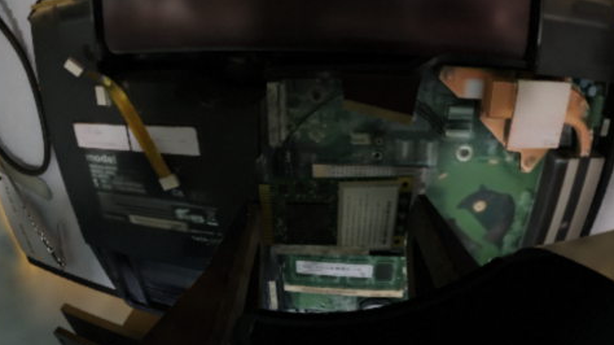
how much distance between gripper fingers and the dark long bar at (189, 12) 4 in
